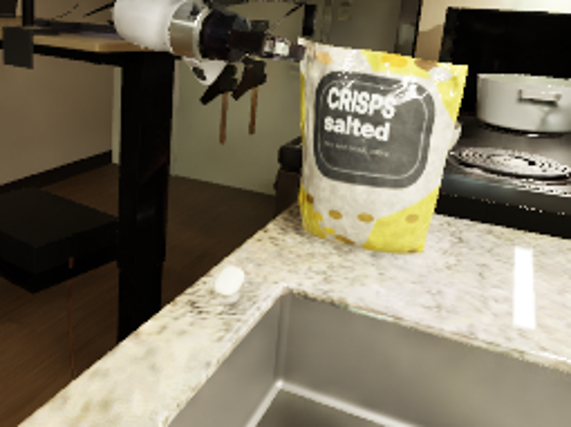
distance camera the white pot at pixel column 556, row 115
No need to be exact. 144 cm
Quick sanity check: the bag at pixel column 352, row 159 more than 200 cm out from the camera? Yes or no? no
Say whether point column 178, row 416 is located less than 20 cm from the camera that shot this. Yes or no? no
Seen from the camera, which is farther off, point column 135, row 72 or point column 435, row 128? point column 135, row 72
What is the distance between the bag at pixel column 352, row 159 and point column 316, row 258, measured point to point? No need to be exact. 14 cm
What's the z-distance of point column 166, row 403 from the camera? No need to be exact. 50 cm
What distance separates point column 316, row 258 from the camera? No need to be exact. 82 cm
